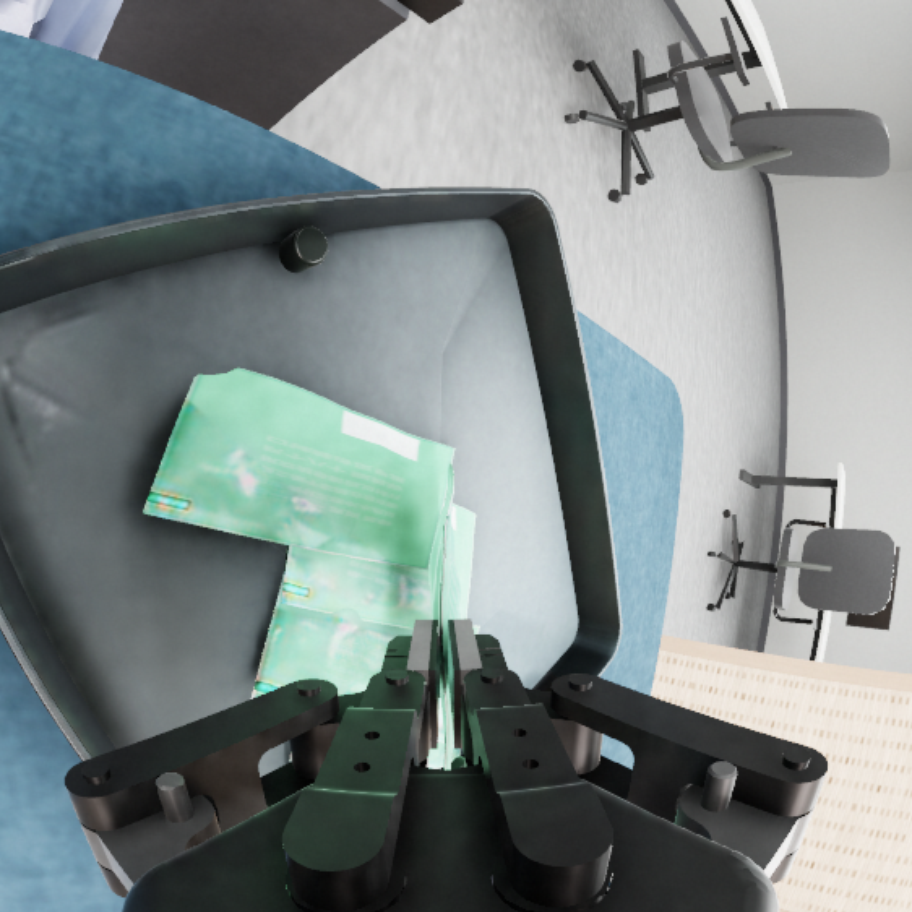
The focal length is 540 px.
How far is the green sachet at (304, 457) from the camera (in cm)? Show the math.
True size ≈ 5.4 cm
Edge pixels: (285, 544), (318, 396)
Size in the image = sqrt((318 - 285)^2 + (544 - 396)^2) = 152 px
Depth = focal length * true size / size in the image = 540 * 5.4 / 152 = 19.2 cm
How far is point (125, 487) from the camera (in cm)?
14.5
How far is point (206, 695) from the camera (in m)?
0.163
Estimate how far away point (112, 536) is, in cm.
14.1
